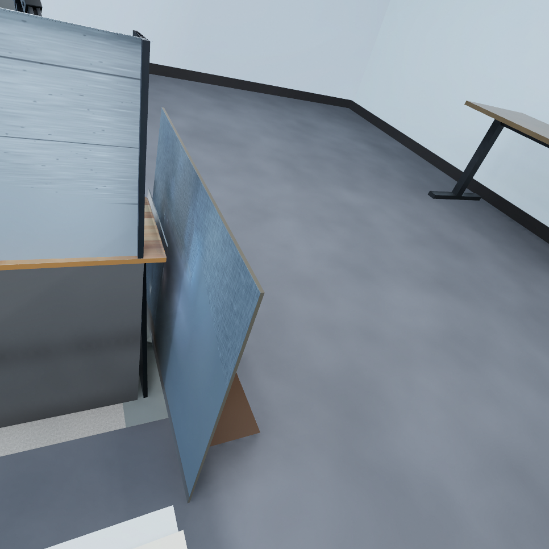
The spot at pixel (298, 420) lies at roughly 45 in from the camera.
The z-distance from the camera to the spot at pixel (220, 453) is 40 in.
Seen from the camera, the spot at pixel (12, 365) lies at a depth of 32 in.
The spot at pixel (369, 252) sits 82 in from the camera.
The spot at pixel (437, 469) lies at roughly 45 in from the camera.
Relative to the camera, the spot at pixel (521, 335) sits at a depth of 72 in.
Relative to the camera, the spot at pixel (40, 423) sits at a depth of 38 in.
